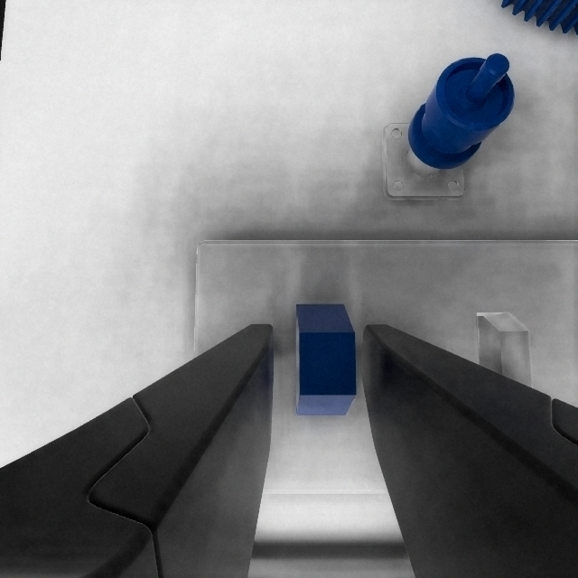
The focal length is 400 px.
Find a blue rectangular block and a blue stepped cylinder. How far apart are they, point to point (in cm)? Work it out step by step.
Blue rectangular block: at (319, 347), depth ≈ 6.3 cm
Blue stepped cylinder: at (452, 138), depth ≈ 7.0 cm
Offset in the image plane ≈ 4.3 cm
Depth offset = 7.0 - 6.3 = 0.7 cm
Total distance = √(offset in the image plane² + depth offset²) = √(4.3² + 0.7²) = 4.4 cm
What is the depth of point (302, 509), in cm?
8.4
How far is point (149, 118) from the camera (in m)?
0.094
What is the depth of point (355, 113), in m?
0.094
